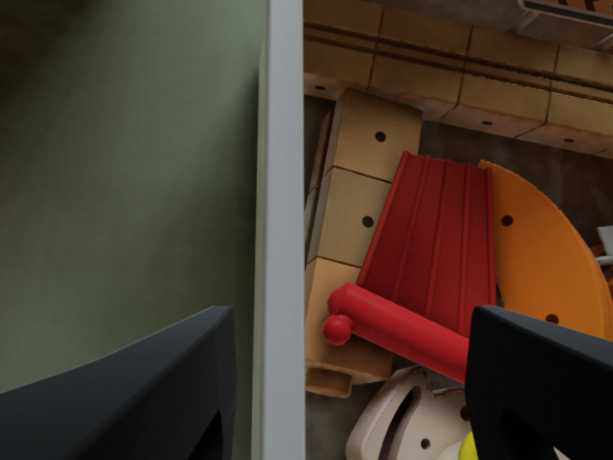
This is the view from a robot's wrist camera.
- i need the depth for the long tan track located at (596, 85)
Give it in mm.
= 247
- i need the depth for the spot at pixel (591, 309)
Give it in mm.
= 214
- i need the depth for the spot at pixel (189, 111)
Give it in mm.
= 260
- i need the depth for the spot at pixel (392, 81)
Give it in mm.
= 241
- i need the depth for the spot at pixel (236, 127)
Give it in mm.
= 265
- i need the depth for the spot at pixel (202, 456)
Give it in mm.
= 71
- The spot at pixel (189, 3) — depth? Give it in mm.
= 275
- Determine whether the spot at pixel (572, 451) is positioned at a distance of less than 22 millimetres from the camera. Return a boolean.
= false
